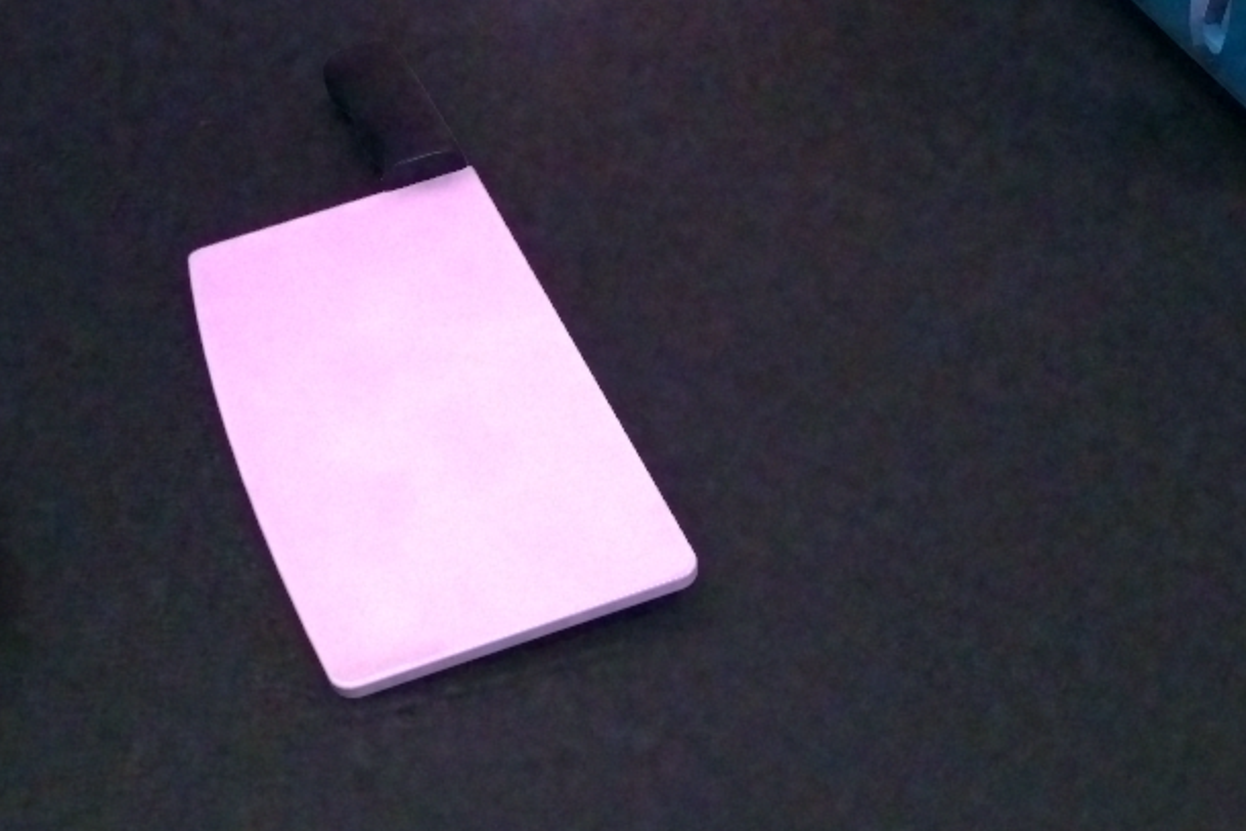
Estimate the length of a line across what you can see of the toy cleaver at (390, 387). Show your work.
True size ≈ 5.3 cm
Edges: (239, 474), (547, 298)
Apparent size = √((547 − 239)² + (474 − 298)²) = 355 px
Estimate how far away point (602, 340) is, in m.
0.190
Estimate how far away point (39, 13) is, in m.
0.309
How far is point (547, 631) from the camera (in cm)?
14.2
